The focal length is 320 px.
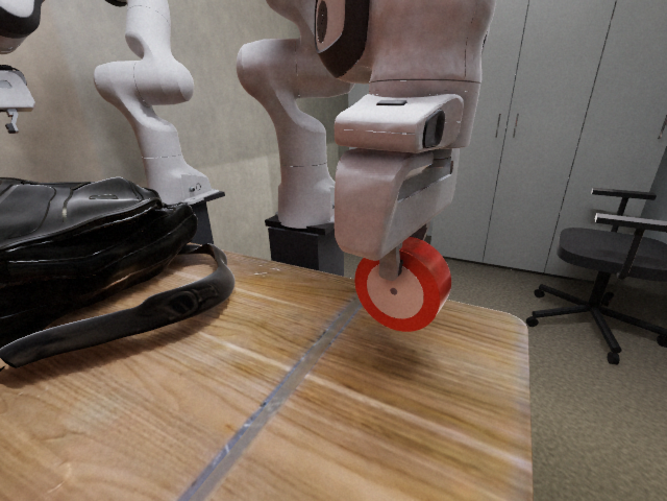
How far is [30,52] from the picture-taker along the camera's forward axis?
3.411 ft

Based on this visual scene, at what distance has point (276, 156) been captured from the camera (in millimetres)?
2210

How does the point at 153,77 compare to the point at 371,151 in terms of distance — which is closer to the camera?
the point at 371,151

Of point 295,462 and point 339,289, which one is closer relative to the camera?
point 295,462

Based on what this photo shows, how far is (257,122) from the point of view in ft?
6.562

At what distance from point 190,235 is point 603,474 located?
58.16 inches

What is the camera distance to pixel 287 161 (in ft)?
2.341

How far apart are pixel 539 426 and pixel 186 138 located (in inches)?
78.14

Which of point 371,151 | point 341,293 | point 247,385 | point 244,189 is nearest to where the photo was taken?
point 371,151

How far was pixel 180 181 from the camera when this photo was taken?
0.956 meters

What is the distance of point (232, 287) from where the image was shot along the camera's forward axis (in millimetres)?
497

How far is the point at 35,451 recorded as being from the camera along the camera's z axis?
0.889ft

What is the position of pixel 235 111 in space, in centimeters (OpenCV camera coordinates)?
(-56.1, -79.3, 182.4)

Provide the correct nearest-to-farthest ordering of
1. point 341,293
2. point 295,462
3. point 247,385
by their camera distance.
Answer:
point 295,462 < point 247,385 < point 341,293

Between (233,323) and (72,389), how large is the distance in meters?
0.175

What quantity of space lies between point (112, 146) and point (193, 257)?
1.002 metres

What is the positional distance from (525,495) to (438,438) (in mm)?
67

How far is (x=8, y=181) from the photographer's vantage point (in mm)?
564

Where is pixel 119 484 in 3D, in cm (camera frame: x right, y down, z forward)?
(-16.4, 17.9, 24.5)

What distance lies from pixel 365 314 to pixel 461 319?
0.416 feet

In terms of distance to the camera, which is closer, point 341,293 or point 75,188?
point 341,293

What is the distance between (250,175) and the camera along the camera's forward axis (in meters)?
2.017

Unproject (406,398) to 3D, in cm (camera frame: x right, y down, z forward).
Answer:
(7.2, 14.4, 31.2)
